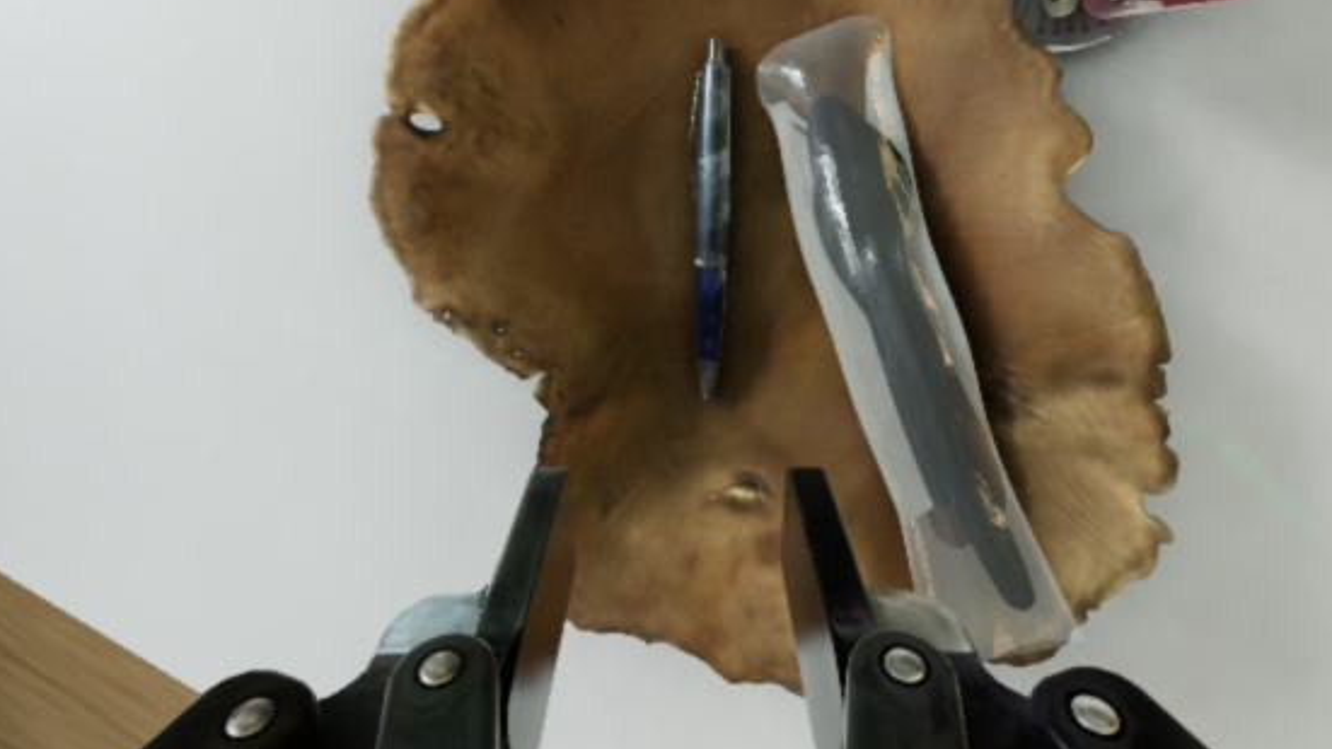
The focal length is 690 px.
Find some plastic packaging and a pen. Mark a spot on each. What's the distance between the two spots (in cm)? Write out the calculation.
Plastic packaging: at (840, 228), depth ≈ 24.0 cm
Pen: at (711, 182), depth ≈ 25.7 cm
Offset across the image ≈ 4.8 cm
Depth offset = 25.7 − 24.0 = 1.7 cm
Total distance = √(offset across the image² + depth offset²) = √(4.8² + 1.7²) = 5.1 cm
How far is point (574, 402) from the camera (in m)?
0.244
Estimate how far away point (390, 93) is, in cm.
23.4
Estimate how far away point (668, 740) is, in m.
0.298
